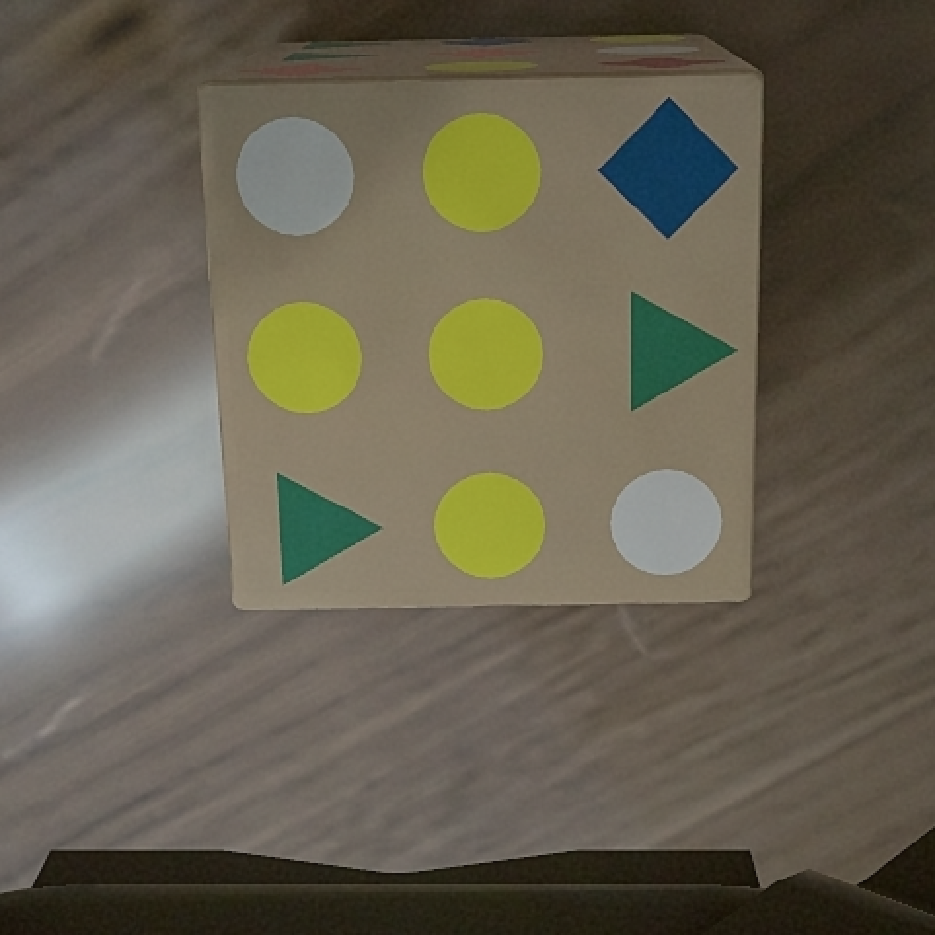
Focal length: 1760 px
gripper aperture needed for the beige patterned cube located at (415, 382)? [metres]
Approx. 0.056 metres.
depth of the beige patterned cube located at (415, 382)
[metres]
Approx. 0.183 metres.
